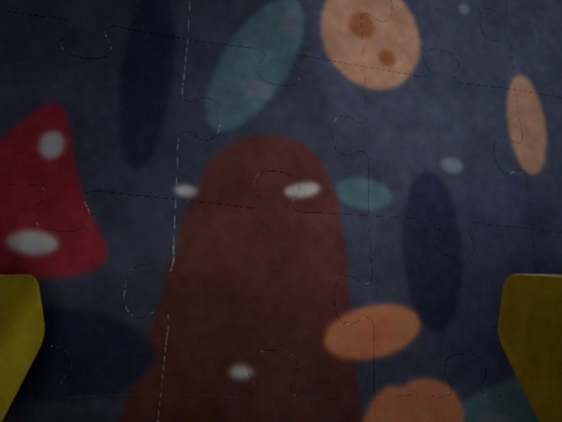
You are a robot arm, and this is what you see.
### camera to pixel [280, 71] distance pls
141 mm

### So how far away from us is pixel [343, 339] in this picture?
125 mm

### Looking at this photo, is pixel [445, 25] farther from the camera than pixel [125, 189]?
yes

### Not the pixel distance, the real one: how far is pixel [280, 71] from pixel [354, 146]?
30 mm

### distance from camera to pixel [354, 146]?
141 mm

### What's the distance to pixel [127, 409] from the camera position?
110 mm

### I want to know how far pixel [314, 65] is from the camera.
145 mm

